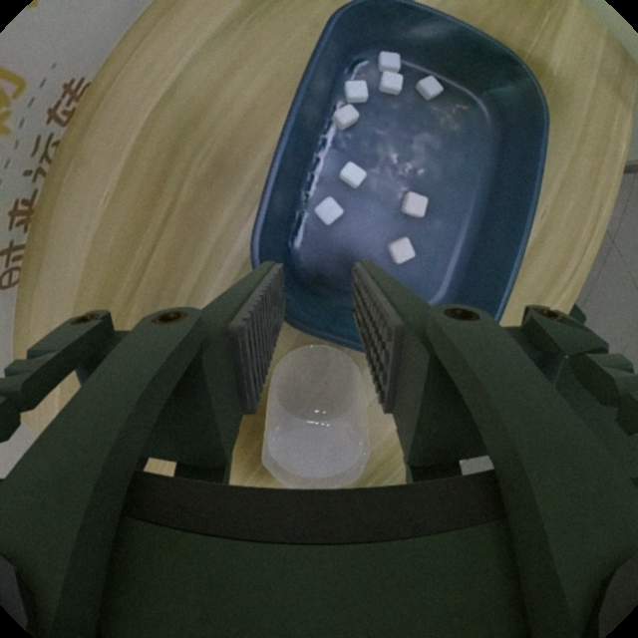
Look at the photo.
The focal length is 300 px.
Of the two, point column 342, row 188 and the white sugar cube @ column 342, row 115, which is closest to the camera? white sugar cube @ column 342, row 115
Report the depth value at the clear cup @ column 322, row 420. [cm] 15.6
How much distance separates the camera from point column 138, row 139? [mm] 192
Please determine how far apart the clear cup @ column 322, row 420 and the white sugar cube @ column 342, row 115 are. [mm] 202
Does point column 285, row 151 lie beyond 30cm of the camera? no
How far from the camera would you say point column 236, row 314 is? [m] 0.061
